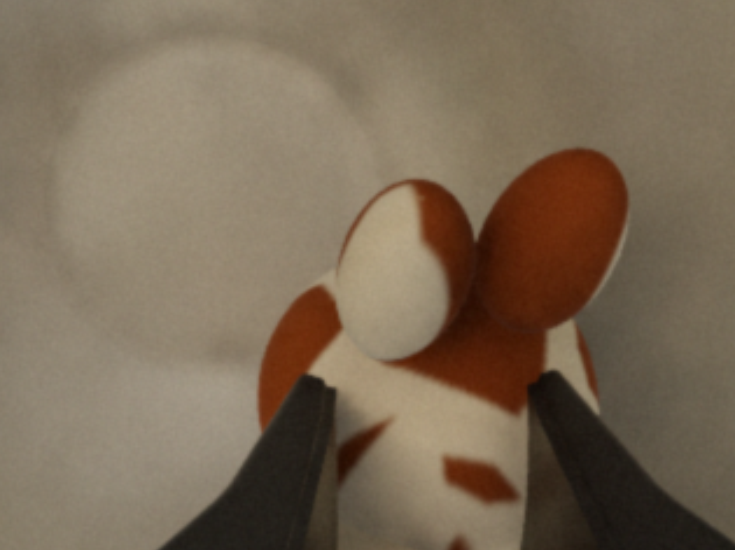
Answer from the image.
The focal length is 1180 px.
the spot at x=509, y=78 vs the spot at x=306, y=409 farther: the spot at x=509, y=78
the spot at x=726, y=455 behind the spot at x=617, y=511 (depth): 6 cm
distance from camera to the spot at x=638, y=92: 15 cm
